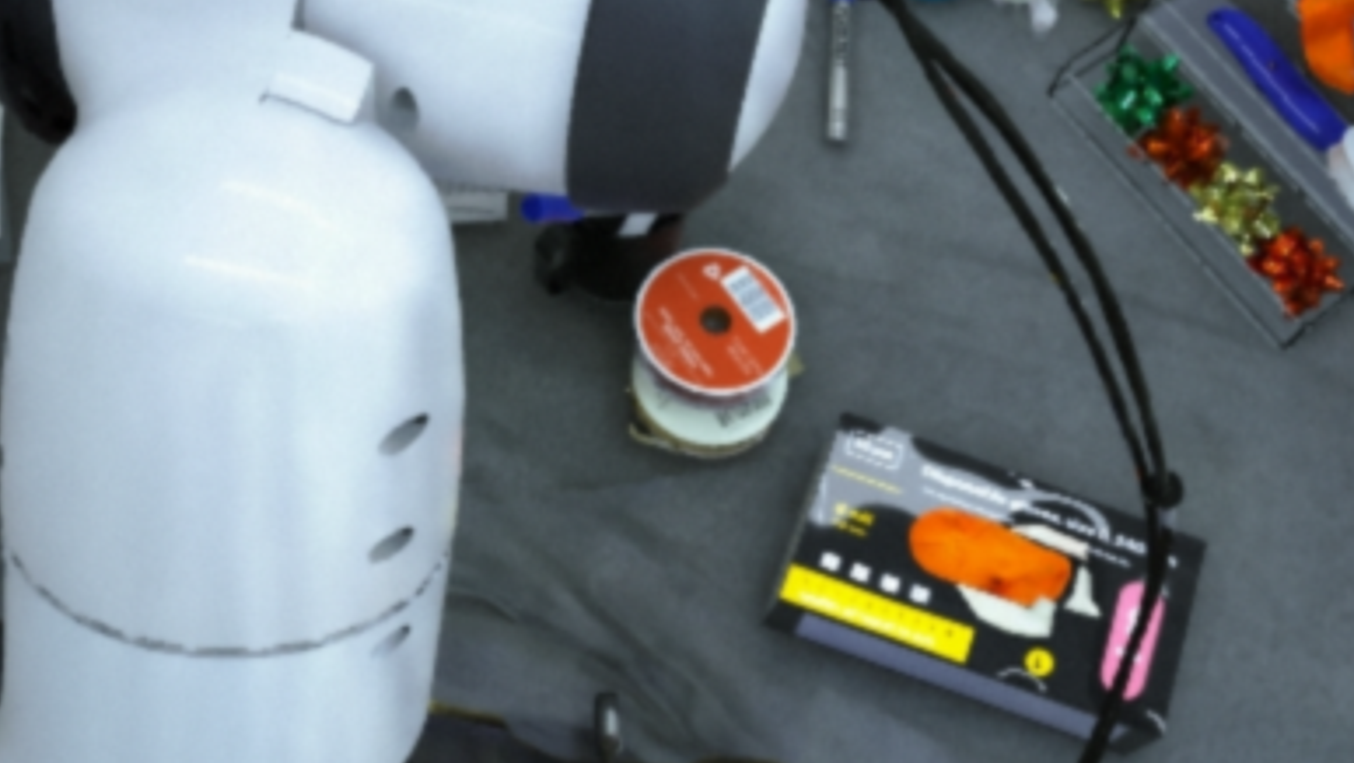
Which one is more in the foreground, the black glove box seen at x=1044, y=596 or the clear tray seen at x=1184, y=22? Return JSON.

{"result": "black glove box"}

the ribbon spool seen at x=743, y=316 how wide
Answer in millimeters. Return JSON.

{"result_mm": 99}

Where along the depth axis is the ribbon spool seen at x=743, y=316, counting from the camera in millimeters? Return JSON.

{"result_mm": 1037}

